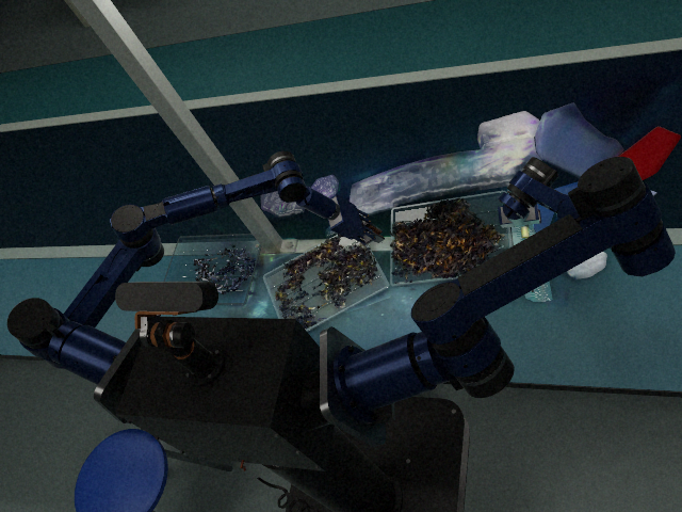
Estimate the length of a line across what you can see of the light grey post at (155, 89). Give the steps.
Real span ≈ 6.0 cm
Endpoints: (146, 97), (168, 80)
Span in the image = sqrt((168 - 146)^2 + (97 - 80)^2) = 28 px
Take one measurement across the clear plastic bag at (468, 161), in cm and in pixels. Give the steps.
Real span ≈ 53.9 cm
Endpoints: (349, 197), (534, 142)
Span in the image = sqrt((534 - 349)^2 + (197 - 142)^2) = 193 px
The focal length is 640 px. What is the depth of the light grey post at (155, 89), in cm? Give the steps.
Distance = focal length * real span / span in the image = 640 * 6.0 / 28 = 137.1 cm
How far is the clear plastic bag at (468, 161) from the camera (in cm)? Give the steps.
Distance = focal length * real span / span in the image = 640 * 53.9 / 193 = 178.7 cm
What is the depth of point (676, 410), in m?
2.002
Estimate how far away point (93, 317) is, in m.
1.358
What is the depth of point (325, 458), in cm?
114.9
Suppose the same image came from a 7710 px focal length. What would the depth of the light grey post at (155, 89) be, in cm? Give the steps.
Distance = focal length * real span / span in the image = 7710 * 6.0 / 28 = 1652.1 cm
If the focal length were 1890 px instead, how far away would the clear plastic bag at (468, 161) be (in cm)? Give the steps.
Distance = focal length * real span / span in the image = 1890 * 53.9 / 193 = 527.8 cm
